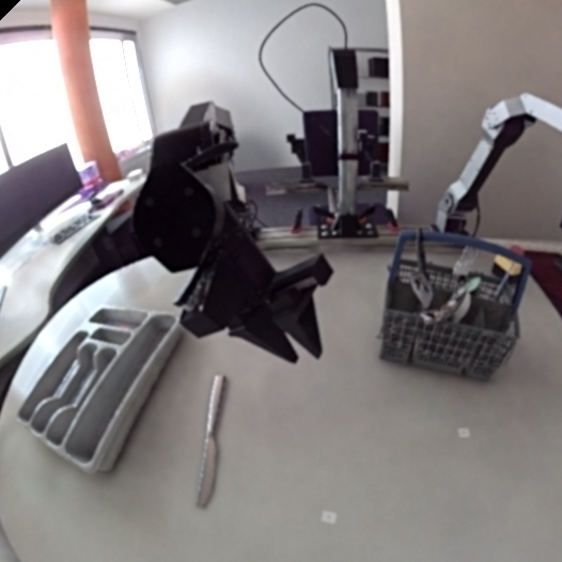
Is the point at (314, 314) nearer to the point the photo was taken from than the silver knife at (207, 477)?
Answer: yes
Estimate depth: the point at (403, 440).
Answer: roughly 339 millimeters
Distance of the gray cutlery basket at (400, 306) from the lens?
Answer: roughly 463 millimeters
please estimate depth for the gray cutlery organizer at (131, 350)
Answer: roughly 509 millimeters
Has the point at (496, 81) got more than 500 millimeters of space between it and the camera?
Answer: yes
